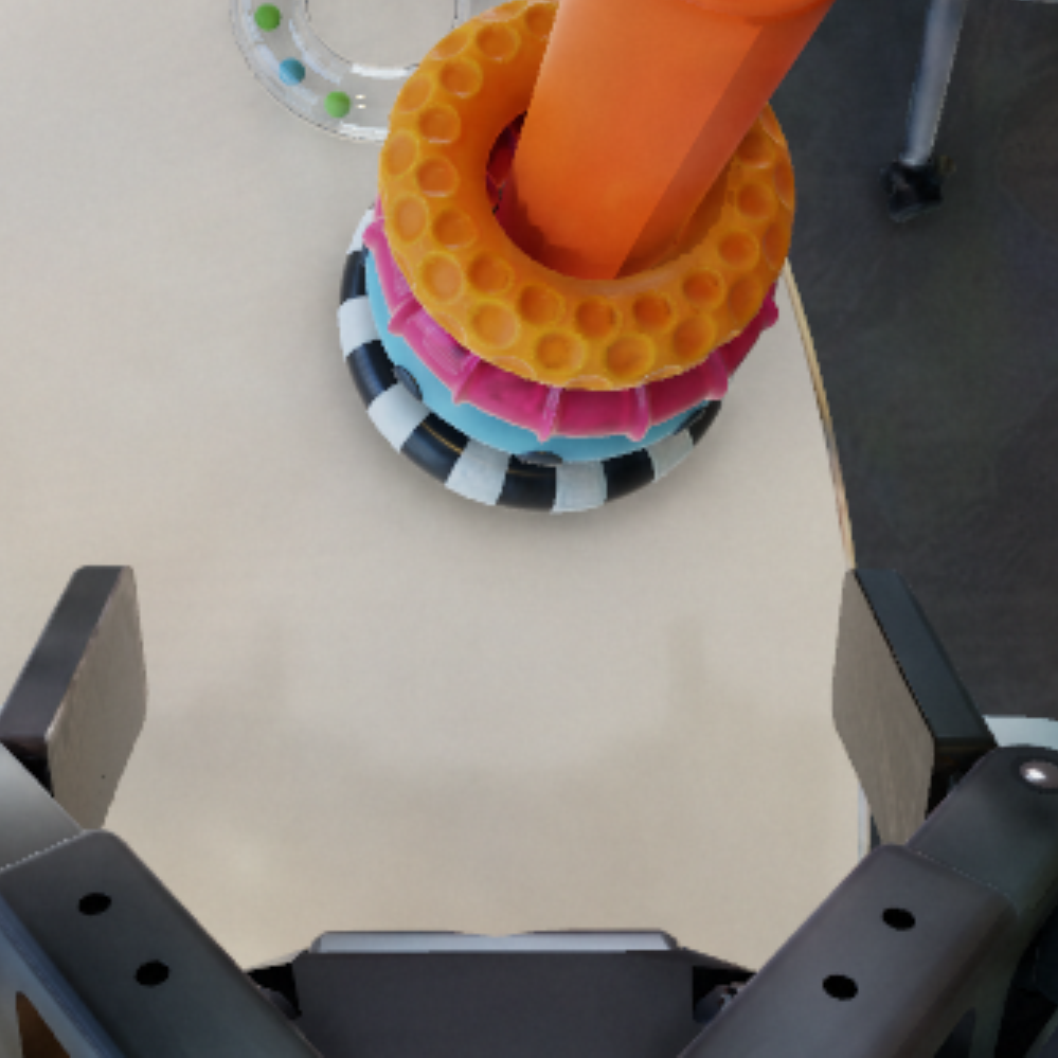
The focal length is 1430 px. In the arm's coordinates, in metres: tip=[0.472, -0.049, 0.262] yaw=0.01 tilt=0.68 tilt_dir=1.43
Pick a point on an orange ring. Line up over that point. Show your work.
Orange ring: at (490, 316)
Going straight down, the gripper lands at: (404, 699)
Offset right in the picture ≈ 0.010 m
Offset up in the picture ≈ 0.068 m
Picture right, in the arm's axes = (cos(yaw), sin(yaw)) = (cos(0.01), sin(0.01)) = (1.000, 0.010)
Picture up, in the arm's axes = (-sin(yaw), cos(yaw)) = (-0.010, 1.000)
Move = offset right × picture right + offset up × picture up = 0.010 × (1.000, 0.010) + 0.068 × (-0.010, 1.000) = (0.009, 0.068) m
Goal = tip + move = (0.472, -0.049) + (0.009, 0.068) = (0.481, 0.019) m
Length of the move = √(0.009² + 0.068²) = 0.069 m
Lined up already (within 0.02 m)? 0.069 ≥ 0.02, so no
